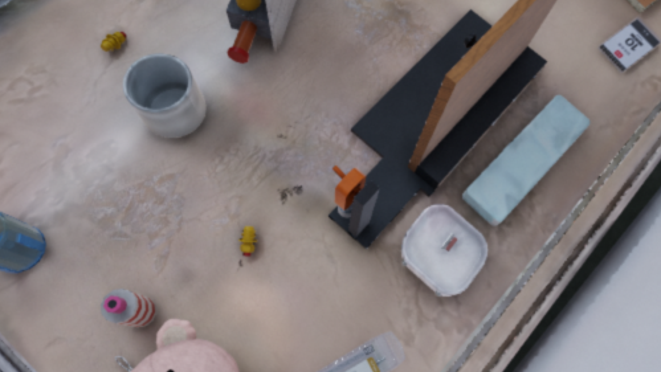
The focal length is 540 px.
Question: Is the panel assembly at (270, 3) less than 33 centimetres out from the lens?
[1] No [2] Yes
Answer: [1] No

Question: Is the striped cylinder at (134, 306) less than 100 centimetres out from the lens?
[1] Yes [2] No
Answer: [1] Yes

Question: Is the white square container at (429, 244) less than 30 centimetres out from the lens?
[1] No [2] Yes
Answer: [1] No

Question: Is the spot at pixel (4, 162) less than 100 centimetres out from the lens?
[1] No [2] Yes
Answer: [2] Yes

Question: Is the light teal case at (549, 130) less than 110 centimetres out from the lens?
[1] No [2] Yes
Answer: [2] Yes

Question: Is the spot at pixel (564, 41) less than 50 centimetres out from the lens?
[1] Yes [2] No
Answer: [2] No

